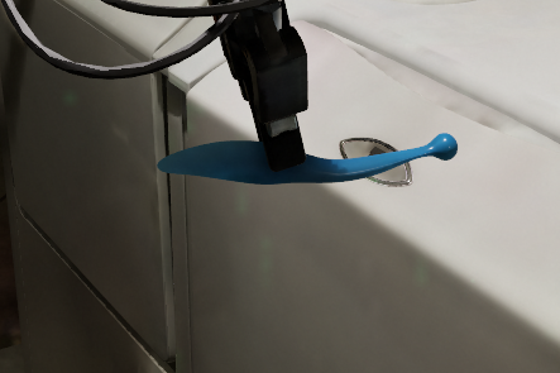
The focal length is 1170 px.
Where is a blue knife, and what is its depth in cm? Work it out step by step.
Pixel: (195, 159)
Endpoints: (157, 166), (454, 155)
Size in pixels = √((454 − 157)² + (166 − 155)²) = 297 px
True size ≈ 17.6 cm
Distance from the camera = focal length × true size ÷ size in pixels = 1170 × 17.6 ÷ 297 = 69.3 cm
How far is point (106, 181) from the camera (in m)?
1.522
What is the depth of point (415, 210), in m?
0.920
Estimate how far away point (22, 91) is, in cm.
174.6
